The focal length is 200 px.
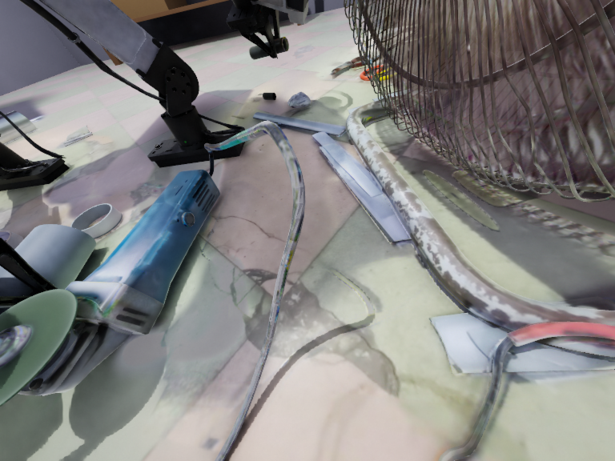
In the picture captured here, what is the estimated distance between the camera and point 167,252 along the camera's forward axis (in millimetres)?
225

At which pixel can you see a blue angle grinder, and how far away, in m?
(119, 303), 0.174 m

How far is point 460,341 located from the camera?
0.154m

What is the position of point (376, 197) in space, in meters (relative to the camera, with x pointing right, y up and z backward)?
(0.093, 0.045, -0.269)

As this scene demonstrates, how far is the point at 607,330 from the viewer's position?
122 mm

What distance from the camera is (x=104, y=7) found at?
0.253 meters

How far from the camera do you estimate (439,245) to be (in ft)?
0.606

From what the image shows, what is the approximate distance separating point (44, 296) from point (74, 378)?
68 mm

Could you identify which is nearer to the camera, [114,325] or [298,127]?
[114,325]

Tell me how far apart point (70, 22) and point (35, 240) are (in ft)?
0.898

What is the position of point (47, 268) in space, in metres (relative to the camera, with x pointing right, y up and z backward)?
(-0.295, -0.043, -0.228)

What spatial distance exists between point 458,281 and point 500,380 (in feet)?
0.220

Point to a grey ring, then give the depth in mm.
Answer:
[89,214], 335 mm

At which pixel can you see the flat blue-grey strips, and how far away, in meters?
(364,186), 0.286 meters

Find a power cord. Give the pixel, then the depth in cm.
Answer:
(299, 218), 9.3 cm

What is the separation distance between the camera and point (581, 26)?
0.273 ft

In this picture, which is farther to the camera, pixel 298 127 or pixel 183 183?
pixel 298 127

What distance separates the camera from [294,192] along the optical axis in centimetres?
8.9

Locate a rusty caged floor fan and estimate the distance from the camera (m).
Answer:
(519, 104), 0.148 m

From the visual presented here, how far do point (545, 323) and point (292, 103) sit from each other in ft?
1.845

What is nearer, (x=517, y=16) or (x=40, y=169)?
(x=517, y=16)

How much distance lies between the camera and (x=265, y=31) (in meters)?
0.384
